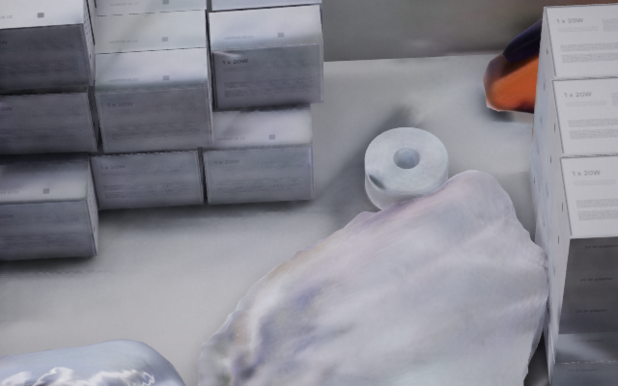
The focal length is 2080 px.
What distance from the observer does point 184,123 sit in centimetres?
181.3

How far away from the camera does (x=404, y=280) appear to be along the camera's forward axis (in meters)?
1.77

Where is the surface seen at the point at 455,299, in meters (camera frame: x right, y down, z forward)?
(0.124, 0.090, 1.754)

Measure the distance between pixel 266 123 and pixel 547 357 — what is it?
32.6 centimetres

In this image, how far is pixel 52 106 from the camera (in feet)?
5.87

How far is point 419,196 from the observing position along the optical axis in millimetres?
1864

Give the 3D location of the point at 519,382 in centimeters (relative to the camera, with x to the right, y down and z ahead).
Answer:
(17.8, 16.0, 175.5)

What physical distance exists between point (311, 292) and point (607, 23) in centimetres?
33.7

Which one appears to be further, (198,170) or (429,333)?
(198,170)

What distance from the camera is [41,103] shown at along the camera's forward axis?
178.6 cm

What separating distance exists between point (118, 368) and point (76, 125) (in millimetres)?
234

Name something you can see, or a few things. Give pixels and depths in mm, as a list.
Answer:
- box [273,58]: 1817 mm

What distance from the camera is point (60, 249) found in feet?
6.10

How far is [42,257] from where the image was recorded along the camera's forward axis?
1.87 meters

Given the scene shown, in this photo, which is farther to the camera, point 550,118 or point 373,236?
point 373,236

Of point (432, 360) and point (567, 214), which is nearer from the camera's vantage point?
point (567, 214)

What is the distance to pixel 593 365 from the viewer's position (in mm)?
1738

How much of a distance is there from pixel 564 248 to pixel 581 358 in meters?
0.14
